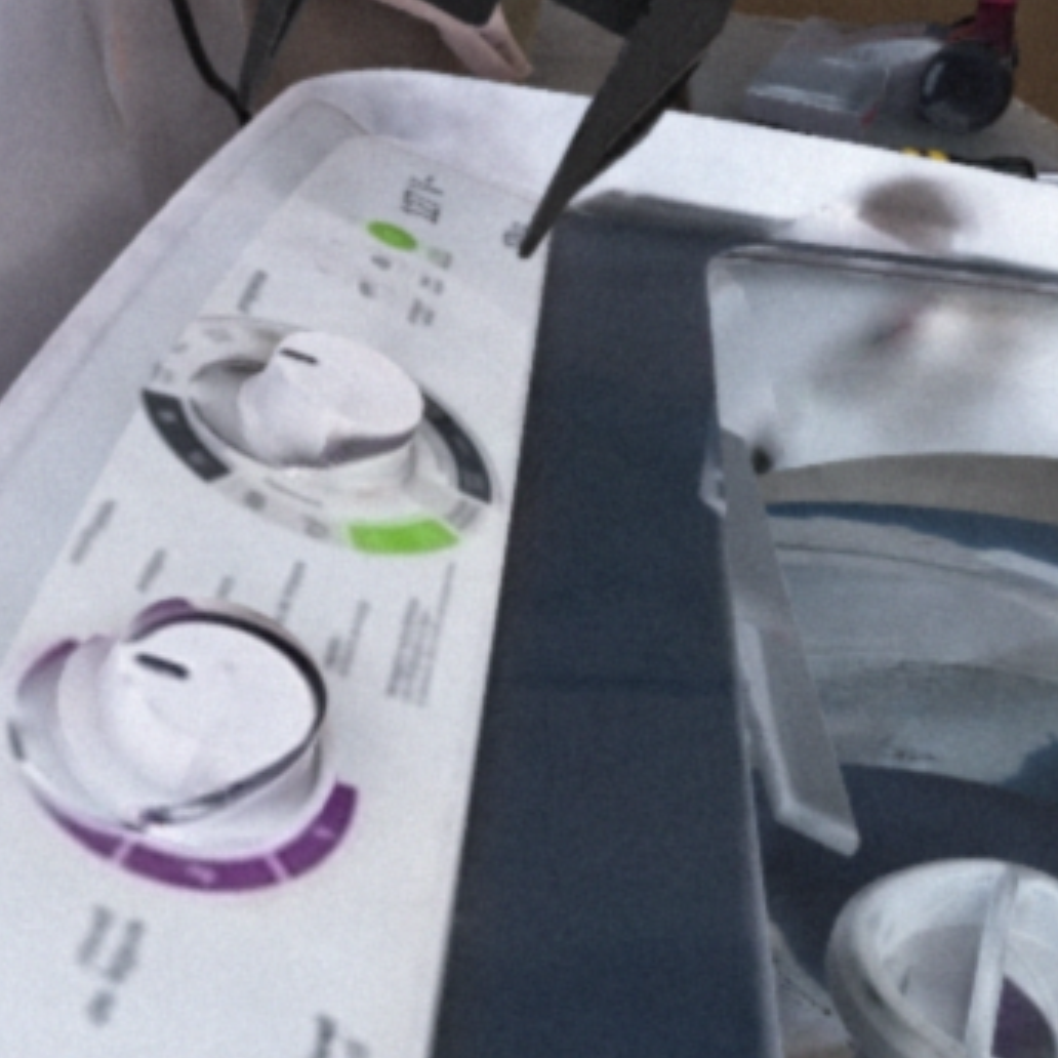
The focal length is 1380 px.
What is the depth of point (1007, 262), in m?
0.61
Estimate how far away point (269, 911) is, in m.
0.26
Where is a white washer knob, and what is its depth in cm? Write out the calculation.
Location: (312, 422)
Edge pixels: (257, 375), (418, 455)
Apparent span = √((418 − 257)² + (455 − 375)²) = 180 px
Real span ≈ 5.3 cm
Depth = focal length × real span ÷ apparent span = 1380 × 5.3 ÷ 180 = 40.6 cm
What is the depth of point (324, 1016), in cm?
25.1
